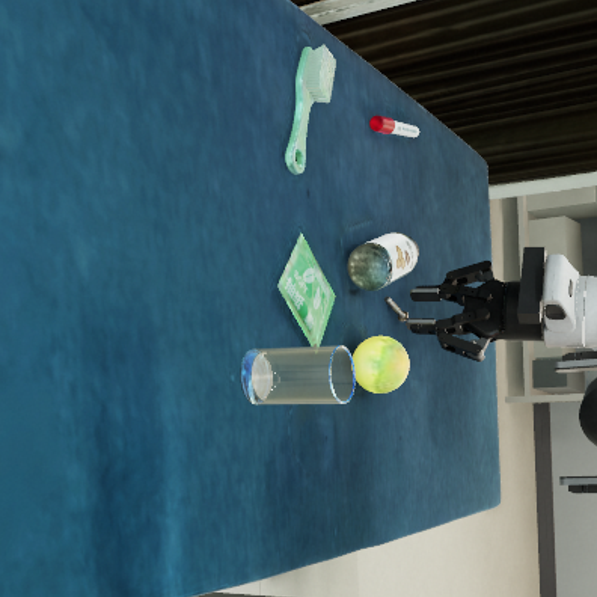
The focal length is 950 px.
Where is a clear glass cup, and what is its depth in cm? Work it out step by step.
Position in the image: (284, 371)
Edges: (239, 376), (355, 374)
Size in the image = sqrt((355 - 239)^2 + (376 - 374)^2) = 116 px
True size ≈ 11.1 cm
Distance from the camera = focal length * true size / size in the image = 950 * 11.1 / 116 = 90.9 cm
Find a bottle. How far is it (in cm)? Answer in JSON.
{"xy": [400, 254], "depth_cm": 113.8}
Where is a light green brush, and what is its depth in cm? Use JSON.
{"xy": [306, 83], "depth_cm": 103.7}
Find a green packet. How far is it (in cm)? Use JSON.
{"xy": [305, 288], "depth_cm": 102.6}
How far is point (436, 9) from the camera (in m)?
1.53
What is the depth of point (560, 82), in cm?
167.7
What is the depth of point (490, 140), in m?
1.88
